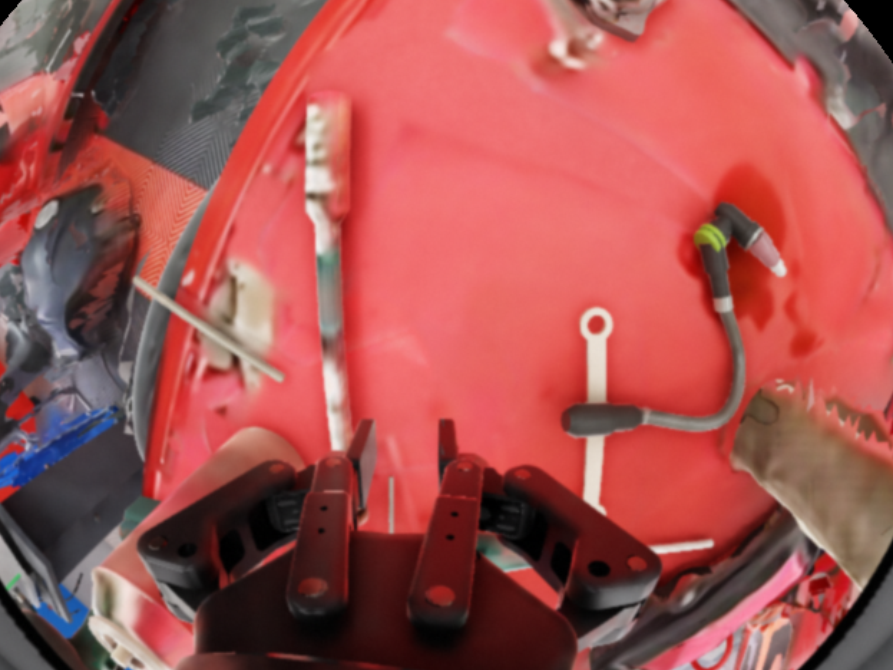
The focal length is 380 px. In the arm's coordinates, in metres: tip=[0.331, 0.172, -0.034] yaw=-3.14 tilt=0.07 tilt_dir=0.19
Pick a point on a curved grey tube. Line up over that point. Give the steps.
Curved grey tube: at (585, 415)
Where the gripper would land: (419, 396)
Gap right in the picture ≈ 0.089 m
Gap up in the picture ≈ 0.002 m
Picture right, in the arm's axes = (cos(yaw), sin(yaw)) = (cos(-3.14), sin(-3.14)) = (-1.000, -0.002)
Picture up, in the arm's axes = (-sin(yaw), cos(yaw)) = (0.002, -1.000)
Move = gap right × picture right + gap up × picture up = 0.089 × (-1.000, -0.002) + 0.002 × (0.002, -1.000) = (-0.089, -0.002) m
Goal = tip + move = (0.331, 0.172) + (-0.089, -0.002) = (0.242, 0.170) m
Length of the move = √((-0.089)² + (-0.002)²) = 0.089 m
Lined up before the move (within 0.02 m)? 0.089 ≥ 0.02, so no
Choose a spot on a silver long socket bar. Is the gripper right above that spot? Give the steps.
Silver long socket bar: at (327, 220)
Where the gripper would land: (419, 396)
Gap right in the picture ≈ -0.045 m
Gap up in the picture ≈ 0.097 m
Picture right, in the arm's axes = (cos(yaw), sin(yaw)) = (cos(-3.14), sin(-3.14)) = (-1.000, -0.002)
Picture up, in the arm's axes = (-sin(yaw), cos(yaw)) = (0.002, -1.000)
Move = gap right × picture right + gap up × picture up = -0.045 × (-1.000, -0.002) + 0.097 × (0.002, -1.000) = (0.045, -0.097) m
Goal = tip + move = (0.331, 0.172) + (0.045, -0.097) = (0.376, 0.075) m
Length of the move = √(0.045² + (-0.097)²) = 0.107 m
Lined up (within 0.02 m)? 0.107 ≥ 0.02, so no
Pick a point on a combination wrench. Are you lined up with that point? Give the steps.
Combination wrench: at (592, 366)
Where the gripper would land: (419, 396)
Gap right in the picture ≈ 0.096 m
Gap up in the picture ≈ 0.023 m
Picture right, in the arm's axes = (cos(yaw), sin(yaw)) = (cos(-3.14), sin(-3.14)) = (-1.000, -0.002)
Picture up, in the arm's axes = (-sin(yaw), cos(yaw)) = (0.002, -1.000)
Move = gap right × picture right + gap up × picture up = 0.096 × (-1.000, -0.002) + 0.023 × (0.002, -1.000) = (-0.096, -0.023) m
Goal = tip + move = (0.331, 0.172) + (-0.096, -0.023) = (0.235, 0.149) m
Length of the move = √((-0.096)² + (-0.023)²) = 0.099 m
Lined up (within 0.02 m)? 0.099 ≥ 0.02, so no
